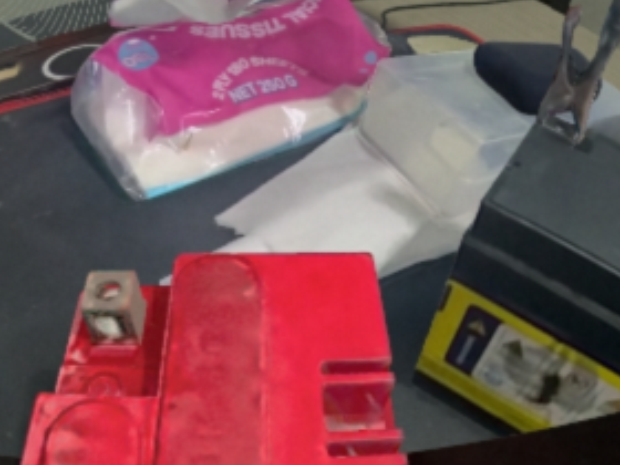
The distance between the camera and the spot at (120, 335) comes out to 11.2 cm.
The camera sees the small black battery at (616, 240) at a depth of 12.6 cm.
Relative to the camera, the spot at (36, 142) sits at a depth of 28.6 cm.
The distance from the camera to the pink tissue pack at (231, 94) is 27.4 cm.
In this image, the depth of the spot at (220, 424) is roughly 8.7 cm.
